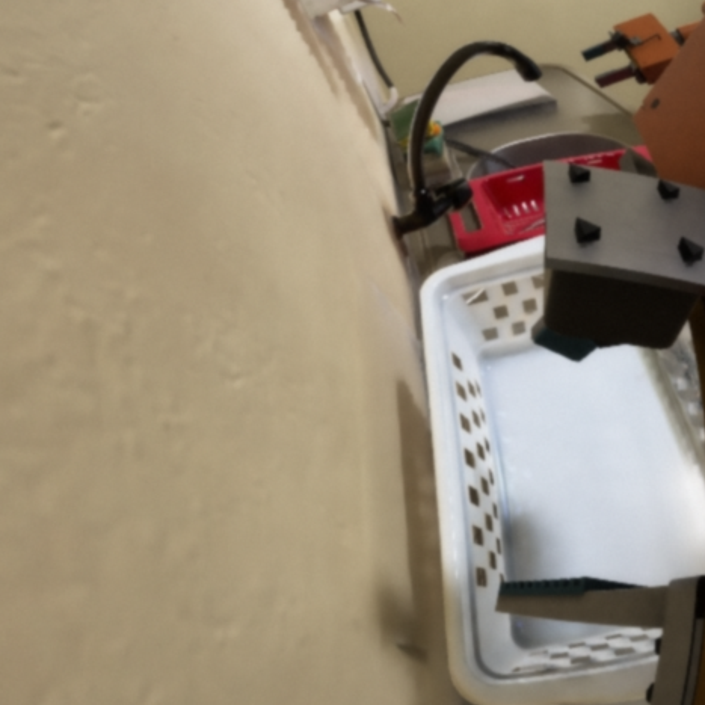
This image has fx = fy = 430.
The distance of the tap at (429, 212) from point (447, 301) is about 283mm.
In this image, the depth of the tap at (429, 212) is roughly 509mm.
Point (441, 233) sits 653mm from the camera.
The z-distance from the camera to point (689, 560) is 164mm.
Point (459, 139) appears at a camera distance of 842mm.
